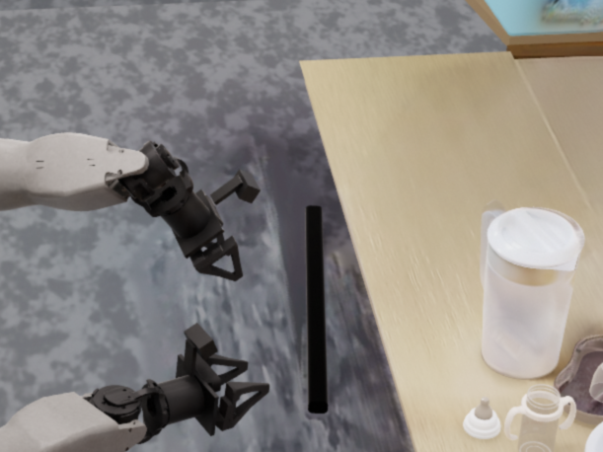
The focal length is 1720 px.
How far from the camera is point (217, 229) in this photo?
2.366 metres

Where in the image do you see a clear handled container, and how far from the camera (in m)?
(533,440), 2.308 m

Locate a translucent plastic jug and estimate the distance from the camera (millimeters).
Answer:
(526, 340), 2434 millimeters

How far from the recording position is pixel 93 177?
90.27 inches

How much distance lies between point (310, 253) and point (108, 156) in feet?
5.292

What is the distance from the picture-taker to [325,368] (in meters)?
3.544

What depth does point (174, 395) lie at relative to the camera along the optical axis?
2.269 m

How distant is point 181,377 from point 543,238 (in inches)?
21.10

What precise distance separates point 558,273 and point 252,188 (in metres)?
0.434

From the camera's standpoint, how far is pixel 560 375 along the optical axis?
8.042ft

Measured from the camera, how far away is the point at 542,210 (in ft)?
8.013

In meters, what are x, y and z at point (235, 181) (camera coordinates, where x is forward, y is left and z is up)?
(2.387, 0.092, 0.062)

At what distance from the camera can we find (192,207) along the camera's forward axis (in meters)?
2.359

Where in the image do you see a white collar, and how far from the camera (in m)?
(492, 423), 2.366 m

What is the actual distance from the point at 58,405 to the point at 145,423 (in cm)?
16.0

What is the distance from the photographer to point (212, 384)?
2292 mm

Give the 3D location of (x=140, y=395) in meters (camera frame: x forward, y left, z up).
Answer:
(2.233, 0.210, -0.221)
